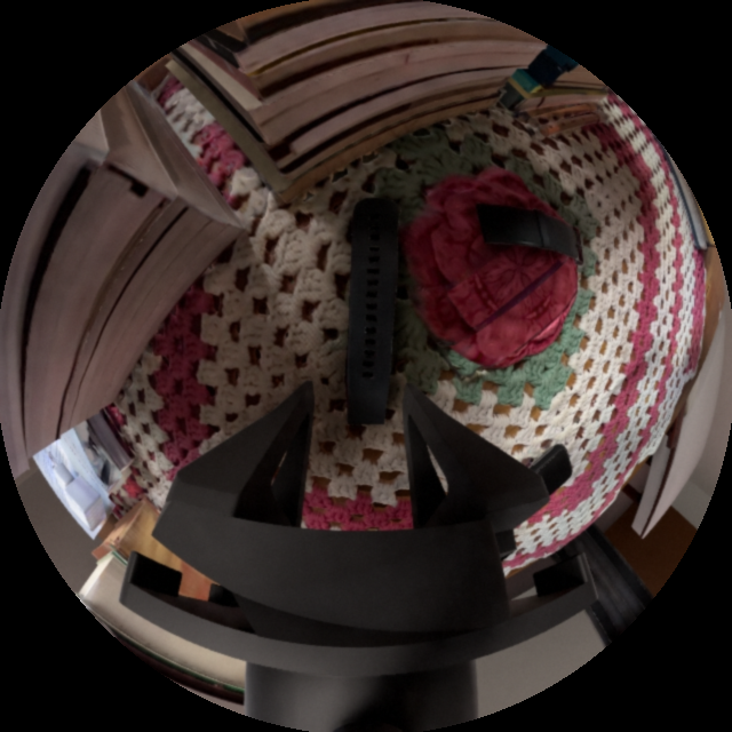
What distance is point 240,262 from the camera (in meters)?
0.114

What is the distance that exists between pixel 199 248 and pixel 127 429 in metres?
0.167

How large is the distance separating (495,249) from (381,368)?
82 mm

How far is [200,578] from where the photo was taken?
5.79 inches

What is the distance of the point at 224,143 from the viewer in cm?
9.3

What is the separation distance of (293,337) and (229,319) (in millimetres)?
38

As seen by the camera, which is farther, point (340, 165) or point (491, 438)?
point (491, 438)

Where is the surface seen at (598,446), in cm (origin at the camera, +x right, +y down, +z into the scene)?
(21.5, 7.4, 15.7)

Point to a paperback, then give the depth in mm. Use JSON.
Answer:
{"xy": [275, 93], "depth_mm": 34}

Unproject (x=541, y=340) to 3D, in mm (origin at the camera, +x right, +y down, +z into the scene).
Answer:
(97, -14, 117)

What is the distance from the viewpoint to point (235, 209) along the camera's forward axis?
0.354 ft

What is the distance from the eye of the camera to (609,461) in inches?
6.34

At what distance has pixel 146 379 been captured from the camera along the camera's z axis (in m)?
0.128

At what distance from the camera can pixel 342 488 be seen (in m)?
0.150

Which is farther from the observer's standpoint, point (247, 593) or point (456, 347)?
point (456, 347)

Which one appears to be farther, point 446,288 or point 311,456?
point 311,456

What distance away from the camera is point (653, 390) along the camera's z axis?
0.485 ft

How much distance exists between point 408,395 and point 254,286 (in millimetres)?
93
